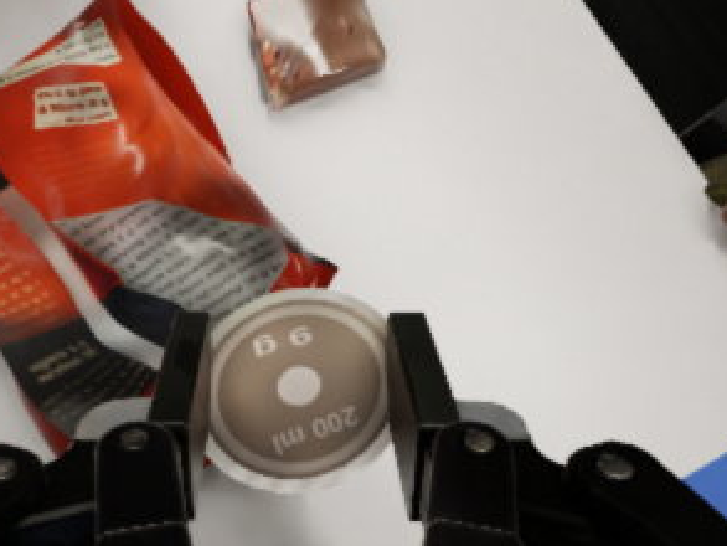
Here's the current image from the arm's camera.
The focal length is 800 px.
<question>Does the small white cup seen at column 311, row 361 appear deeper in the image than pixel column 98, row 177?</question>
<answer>Nope</answer>
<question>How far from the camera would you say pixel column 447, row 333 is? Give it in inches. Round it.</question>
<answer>About 13 in</answer>
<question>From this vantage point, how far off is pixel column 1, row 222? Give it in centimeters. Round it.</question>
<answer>About 24 cm</answer>
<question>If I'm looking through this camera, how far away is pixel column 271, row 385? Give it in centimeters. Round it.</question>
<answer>About 16 cm</answer>
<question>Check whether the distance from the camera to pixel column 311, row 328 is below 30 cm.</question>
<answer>Yep</answer>
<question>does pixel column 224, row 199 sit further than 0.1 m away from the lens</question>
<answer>Yep</answer>
